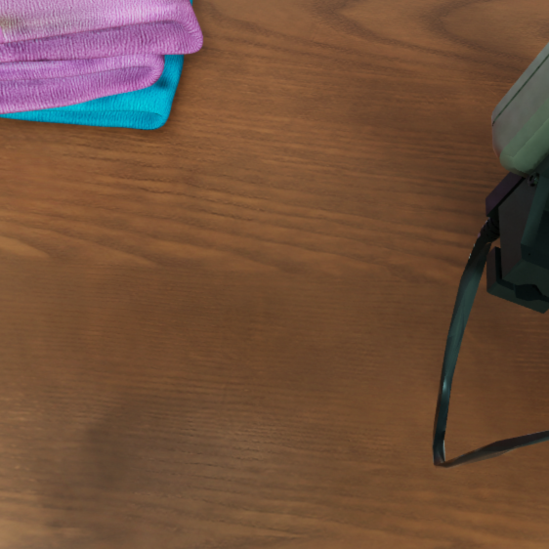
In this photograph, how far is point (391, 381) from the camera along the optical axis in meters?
0.587

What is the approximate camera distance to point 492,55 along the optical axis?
2.390 feet

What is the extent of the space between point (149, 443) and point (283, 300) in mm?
137

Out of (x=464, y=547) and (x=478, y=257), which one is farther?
(x=464, y=547)

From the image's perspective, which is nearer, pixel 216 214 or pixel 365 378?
pixel 365 378

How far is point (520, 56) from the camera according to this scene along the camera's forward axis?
2.403 ft

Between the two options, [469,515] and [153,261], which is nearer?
[469,515]

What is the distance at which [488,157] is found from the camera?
681mm

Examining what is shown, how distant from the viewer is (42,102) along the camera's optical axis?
0.608 meters

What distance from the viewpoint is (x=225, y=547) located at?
20.58 inches

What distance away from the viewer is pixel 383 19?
0.728 m

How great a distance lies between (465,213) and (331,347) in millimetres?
156

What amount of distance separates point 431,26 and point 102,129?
0.968ft

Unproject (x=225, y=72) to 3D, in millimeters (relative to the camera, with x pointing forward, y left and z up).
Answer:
(679, 39, 160)

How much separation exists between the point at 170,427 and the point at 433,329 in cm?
19.6

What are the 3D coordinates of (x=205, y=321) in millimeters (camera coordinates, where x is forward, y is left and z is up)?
(585, 47, -32)

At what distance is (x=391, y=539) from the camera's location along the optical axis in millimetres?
541
